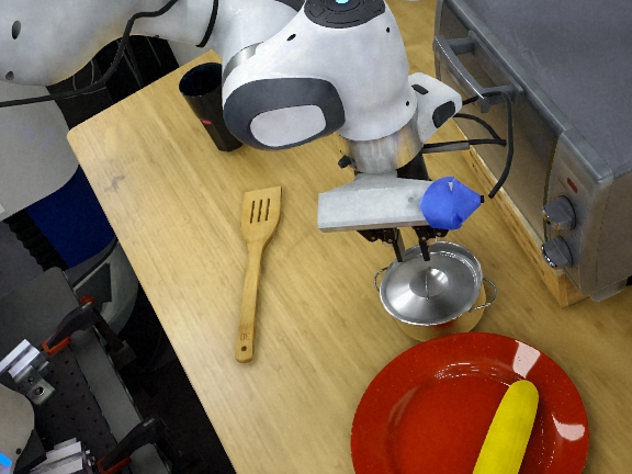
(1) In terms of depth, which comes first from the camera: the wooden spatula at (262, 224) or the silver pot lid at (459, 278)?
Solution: the silver pot lid
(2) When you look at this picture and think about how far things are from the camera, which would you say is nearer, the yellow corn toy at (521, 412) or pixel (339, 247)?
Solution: the yellow corn toy at (521, 412)
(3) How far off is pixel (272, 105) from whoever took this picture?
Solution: 824mm
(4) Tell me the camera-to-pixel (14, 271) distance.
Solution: 2136mm
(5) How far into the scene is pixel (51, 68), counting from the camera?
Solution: 785mm
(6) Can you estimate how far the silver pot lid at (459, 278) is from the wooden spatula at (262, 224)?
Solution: 335mm
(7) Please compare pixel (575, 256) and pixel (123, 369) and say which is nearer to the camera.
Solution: pixel (575, 256)
